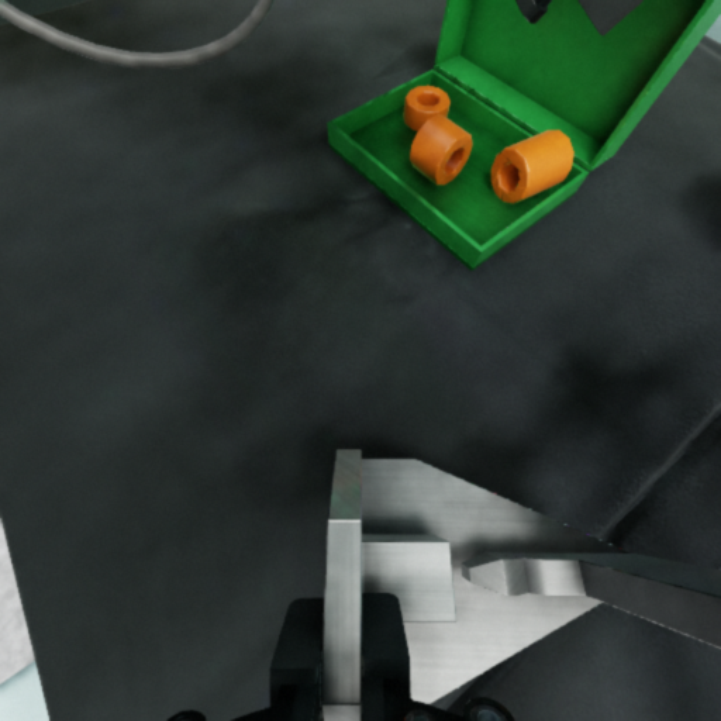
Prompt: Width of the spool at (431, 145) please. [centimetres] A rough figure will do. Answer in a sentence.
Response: In reality, the spool at (431, 145) is 4 cm wide.

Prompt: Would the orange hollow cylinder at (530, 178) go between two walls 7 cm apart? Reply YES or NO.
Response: YES.

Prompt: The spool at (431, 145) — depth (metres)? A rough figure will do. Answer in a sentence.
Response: Measured from the camera, the spool at (431, 145) is 0.19 m away.

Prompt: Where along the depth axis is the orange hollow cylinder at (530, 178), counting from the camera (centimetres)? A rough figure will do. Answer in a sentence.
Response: The range from the camera to the orange hollow cylinder at (530, 178) is 19 cm.

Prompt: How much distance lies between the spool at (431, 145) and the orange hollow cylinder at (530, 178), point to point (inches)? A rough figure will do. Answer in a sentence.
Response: distance from the spool at (431, 145) to the orange hollow cylinder at (530, 178) is roughly 2 in

